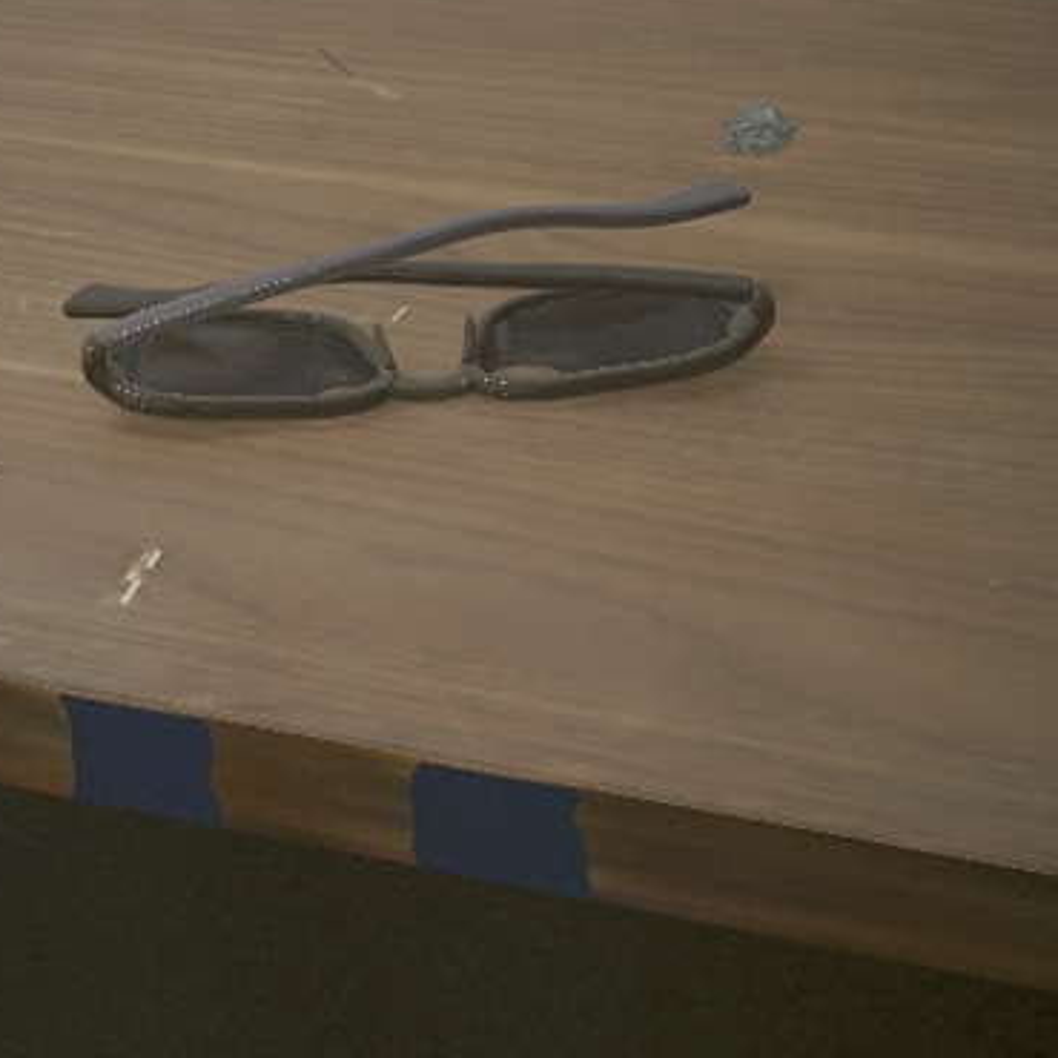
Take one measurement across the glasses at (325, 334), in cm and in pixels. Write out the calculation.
Real size: about 13.4 cm
Edges: (82, 369), (748, 276)
Size in the image = sqrt((748 - 82)^2 + (369 - 276)^2) = 672 px
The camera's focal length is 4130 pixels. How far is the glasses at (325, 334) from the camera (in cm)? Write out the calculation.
Depth = focal length * real size / size in the image = 4130 * 13.4 / 672 = 82.4 cm
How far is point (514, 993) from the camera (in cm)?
214.4
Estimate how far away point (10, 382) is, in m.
0.844
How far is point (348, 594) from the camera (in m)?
0.758
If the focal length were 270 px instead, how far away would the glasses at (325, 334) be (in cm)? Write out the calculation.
Depth = focal length * real size / size in the image = 270 * 13.4 / 672 = 5.4 cm
